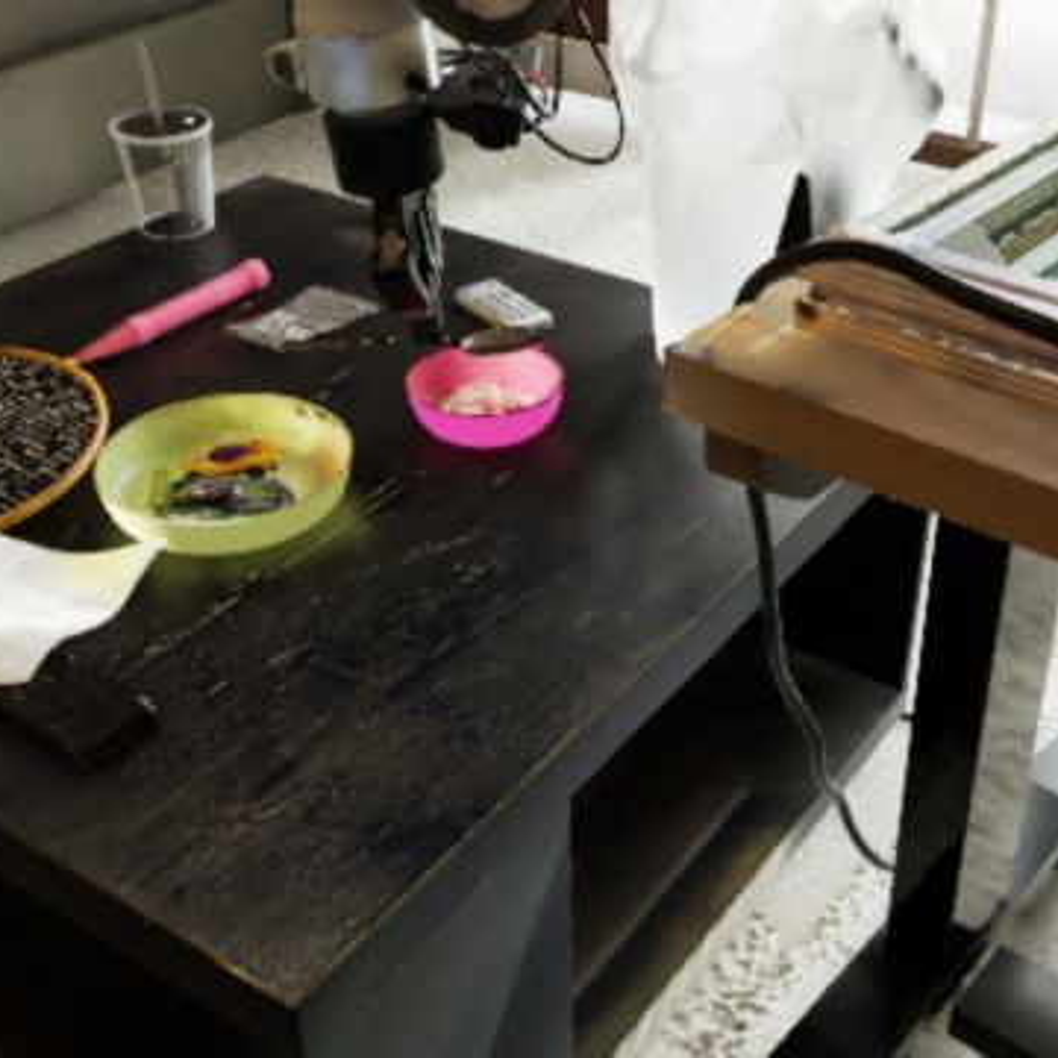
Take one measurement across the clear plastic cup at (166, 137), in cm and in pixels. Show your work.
Actual span ≈ 8.8 cm
Edges: (114, 139), (211, 136)
Span in the image = sqrt((211 - 114)^2 + (139 - 136)^2) = 97 px
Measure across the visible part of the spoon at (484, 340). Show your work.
Actual span ≈ 7.4 cm
Edges: (447, 340), (548, 340)
Span in the image = 548 - 447 = 101 px
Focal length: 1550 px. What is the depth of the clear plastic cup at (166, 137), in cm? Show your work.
Distance from the camera = focal length * actual span / span in the image = 1550 * 8.8 / 97 = 140.6 cm
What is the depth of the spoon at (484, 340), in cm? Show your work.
Distance from the camera = focal length * actual span / span in the image = 1550 * 7.4 / 101 = 113.6 cm
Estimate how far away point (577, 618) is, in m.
1.015
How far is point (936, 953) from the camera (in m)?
1.091
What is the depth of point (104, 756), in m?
0.887
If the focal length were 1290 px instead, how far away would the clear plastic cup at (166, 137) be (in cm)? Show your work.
Distance from the camera = focal length * actual span / span in the image = 1290 * 8.8 / 97 = 117.0 cm
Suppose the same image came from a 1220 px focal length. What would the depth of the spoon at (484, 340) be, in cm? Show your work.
Distance from the camera = focal length * actual span / span in the image = 1220 * 7.4 / 101 = 89.4 cm
